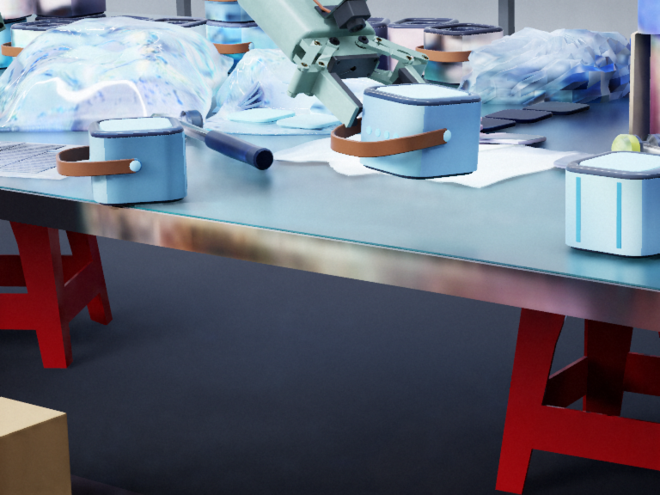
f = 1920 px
Q1. how far away is the blue box at pixel (450, 143) from the spot at pixel (302, 211)
A: 0.08 meters
B: 0.02 meters
C: 0.16 meters
D: 0.04 meters
A1. C

Q2. Next, the distance between the hammer at pixel (227, 141) and the dark cap at pixel (515, 116).
A: 0.71 meters
B: 0.38 meters
A2. B

Q3. How far is it from the spot at pixel (209, 438) over to the spot at pixel (38, 16)?
A: 0.60 meters
B: 1.64 meters
C: 0.99 meters
A3. C

